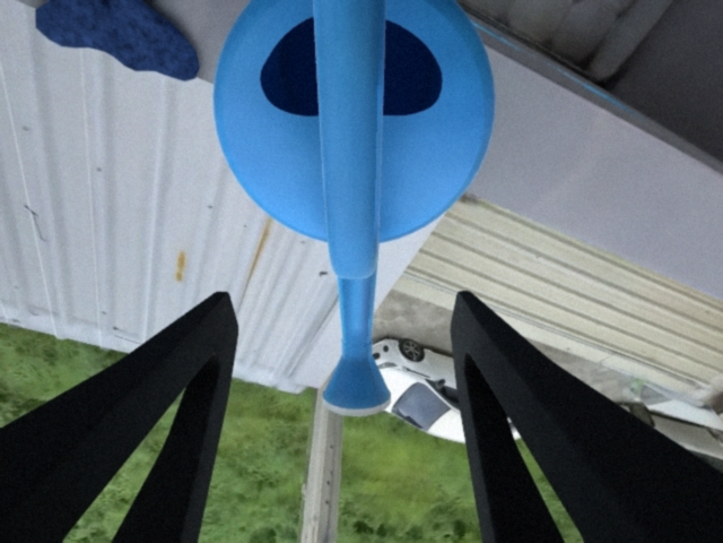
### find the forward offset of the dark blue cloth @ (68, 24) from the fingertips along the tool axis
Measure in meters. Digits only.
0.232

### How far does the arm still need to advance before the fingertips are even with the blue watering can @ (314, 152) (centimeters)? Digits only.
10.1

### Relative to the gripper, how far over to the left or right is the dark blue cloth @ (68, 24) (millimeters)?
left 188

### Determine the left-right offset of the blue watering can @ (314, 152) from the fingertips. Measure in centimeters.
left 1.7

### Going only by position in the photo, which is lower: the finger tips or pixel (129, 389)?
Pixel (129, 389).

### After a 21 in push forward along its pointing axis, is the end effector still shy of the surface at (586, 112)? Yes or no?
No.

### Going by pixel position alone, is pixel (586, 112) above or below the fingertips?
Above.

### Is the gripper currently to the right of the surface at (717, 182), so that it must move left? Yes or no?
No.

